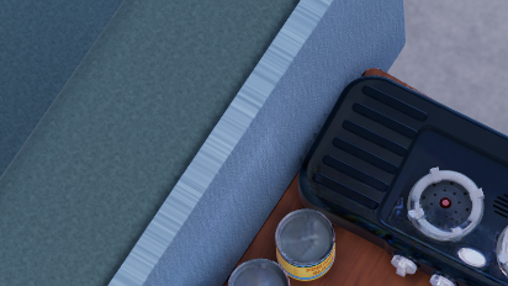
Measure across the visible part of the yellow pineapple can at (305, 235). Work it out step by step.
True size ≈ 8.5 cm
Edge pixels: (305, 208), (305, 282)
Size in pixels = 282 - 208 = 74 px
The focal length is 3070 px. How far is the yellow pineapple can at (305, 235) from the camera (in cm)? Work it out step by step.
Depth = focal length · true size / size in pixels = 3070 · 8.5 / 74 = 352.6 cm
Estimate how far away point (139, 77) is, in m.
3.183
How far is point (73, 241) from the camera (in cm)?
312.3
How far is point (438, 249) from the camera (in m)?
3.421
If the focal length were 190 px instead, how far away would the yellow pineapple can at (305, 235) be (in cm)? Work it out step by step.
Depth = focal length · true size / size in pixels = 190 · 8.5 / 74 = 21.8 cm
